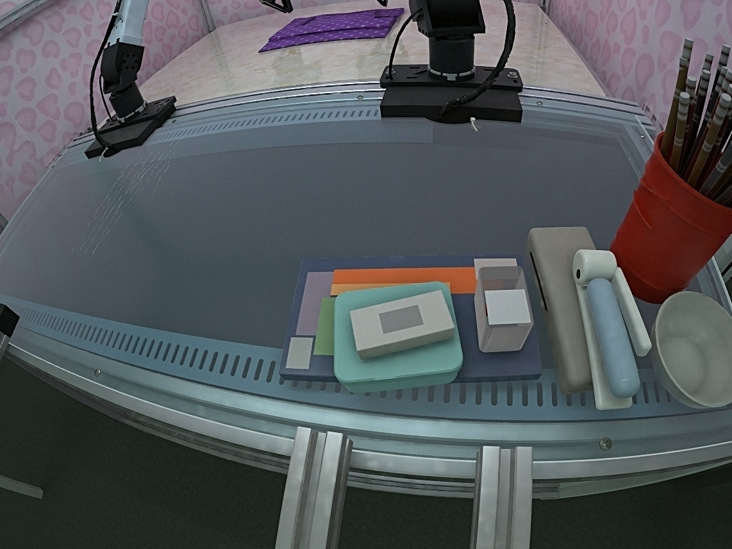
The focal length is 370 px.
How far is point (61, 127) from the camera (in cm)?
55.6
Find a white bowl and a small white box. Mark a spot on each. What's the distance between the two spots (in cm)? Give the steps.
White bowl: pixel (698, 374), depth ≈ 22.1 cm
Small white box: pixel (372, 339), depth ≈ 20.7 cm
Offset across the image ≈ 25.4 cm
Depth offset = 22.1 - 20.7 = 1.4 cm
Distance = sqrt(offset across the image^2 + depth offset^2) = sqrt(25.4^2 + 1.4^2) = 25.4 cm
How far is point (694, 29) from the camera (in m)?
0.300
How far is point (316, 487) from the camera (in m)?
0.179
